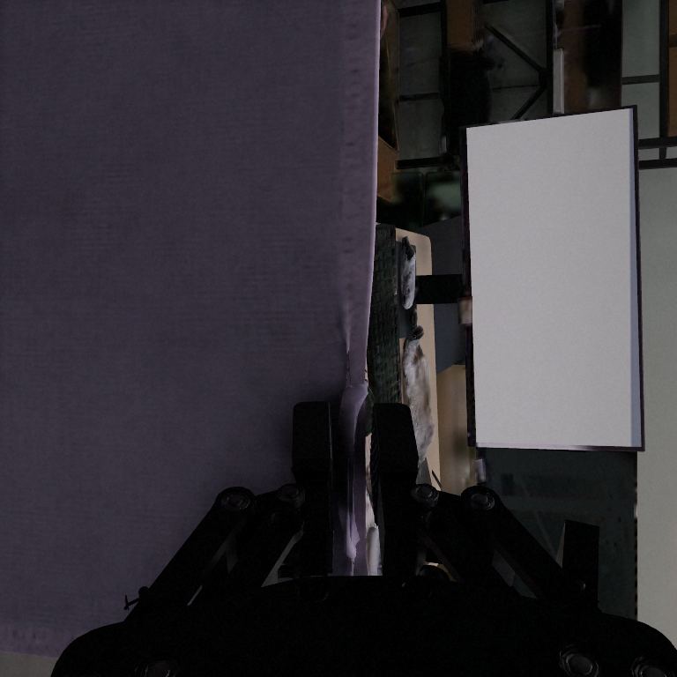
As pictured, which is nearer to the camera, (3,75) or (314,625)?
(314,625)

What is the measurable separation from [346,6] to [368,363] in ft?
4.231

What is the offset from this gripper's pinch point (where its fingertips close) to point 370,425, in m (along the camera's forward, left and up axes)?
(1.217, -0.054, -0.131)

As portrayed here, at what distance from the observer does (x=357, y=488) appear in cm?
17.4

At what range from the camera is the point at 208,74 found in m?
0.185

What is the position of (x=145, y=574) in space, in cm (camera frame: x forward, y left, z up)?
(18.8, 4.6, -5.6)

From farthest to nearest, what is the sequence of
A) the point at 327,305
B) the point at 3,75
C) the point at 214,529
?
1. the point at 3,75
2. the point at 327,305
3. the point at 214,529

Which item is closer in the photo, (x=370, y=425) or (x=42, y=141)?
(x=42, y=141)

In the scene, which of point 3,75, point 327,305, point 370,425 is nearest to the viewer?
point 327,305

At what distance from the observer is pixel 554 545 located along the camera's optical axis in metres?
1.580

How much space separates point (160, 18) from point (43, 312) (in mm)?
76

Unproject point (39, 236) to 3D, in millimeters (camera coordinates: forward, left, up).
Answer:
(193, 73, 25)

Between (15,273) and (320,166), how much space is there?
0.080 m

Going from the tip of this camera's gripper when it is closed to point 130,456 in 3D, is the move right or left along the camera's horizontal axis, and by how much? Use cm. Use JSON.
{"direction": "left", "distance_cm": 5.2}

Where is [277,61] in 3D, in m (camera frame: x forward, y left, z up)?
(0.180, 0.014, 0.063)

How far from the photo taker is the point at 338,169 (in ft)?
0.576

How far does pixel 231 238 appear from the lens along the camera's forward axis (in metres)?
0.181

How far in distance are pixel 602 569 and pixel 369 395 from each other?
1.969 feet

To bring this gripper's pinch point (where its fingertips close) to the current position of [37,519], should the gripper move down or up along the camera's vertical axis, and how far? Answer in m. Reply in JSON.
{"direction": "down", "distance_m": 0.023}

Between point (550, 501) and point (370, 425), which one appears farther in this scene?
point (550, 501)

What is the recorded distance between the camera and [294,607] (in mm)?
120

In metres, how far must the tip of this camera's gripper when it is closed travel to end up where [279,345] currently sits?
0.026

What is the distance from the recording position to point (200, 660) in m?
0.113

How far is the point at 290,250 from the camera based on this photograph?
0.177m

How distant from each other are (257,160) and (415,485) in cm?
8.2

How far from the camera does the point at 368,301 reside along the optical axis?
17.2 centimetres

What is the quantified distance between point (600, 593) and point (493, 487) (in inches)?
11.24
